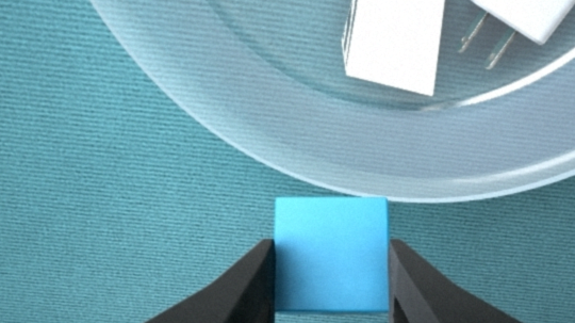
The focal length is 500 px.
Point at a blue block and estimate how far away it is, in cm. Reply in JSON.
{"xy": [337, 249], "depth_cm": 12.5}
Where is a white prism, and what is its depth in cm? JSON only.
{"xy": [378, 18], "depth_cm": 16.3}
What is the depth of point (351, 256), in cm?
12.5
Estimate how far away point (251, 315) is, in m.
0.092
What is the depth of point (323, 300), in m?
0.122
